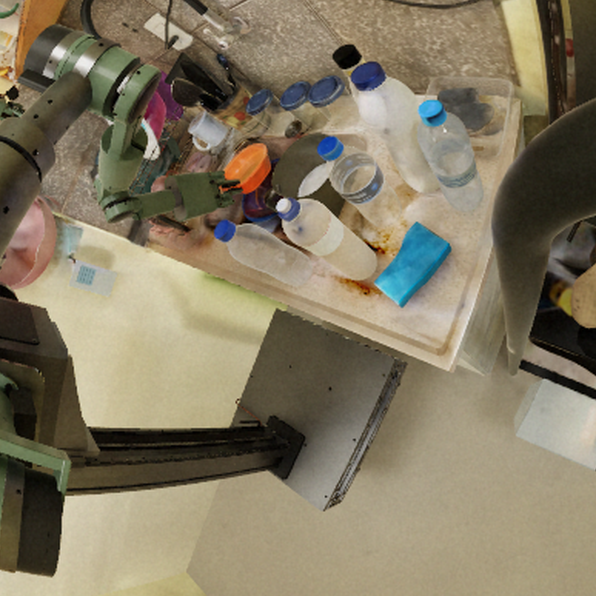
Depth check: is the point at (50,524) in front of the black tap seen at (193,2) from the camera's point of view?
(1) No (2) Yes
(2) Yes
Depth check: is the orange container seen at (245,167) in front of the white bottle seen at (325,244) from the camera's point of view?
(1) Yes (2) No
(2) No
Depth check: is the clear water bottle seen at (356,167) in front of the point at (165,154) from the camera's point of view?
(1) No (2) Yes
(2) Yes
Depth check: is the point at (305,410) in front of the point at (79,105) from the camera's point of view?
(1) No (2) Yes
(1) No
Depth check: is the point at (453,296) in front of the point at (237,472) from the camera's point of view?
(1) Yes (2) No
(1) Yes
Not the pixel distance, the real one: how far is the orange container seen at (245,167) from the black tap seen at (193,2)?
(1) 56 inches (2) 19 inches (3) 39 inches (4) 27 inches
(2) 19 inches
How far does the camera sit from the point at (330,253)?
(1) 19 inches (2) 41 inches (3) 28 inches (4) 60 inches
(1) 19 inches
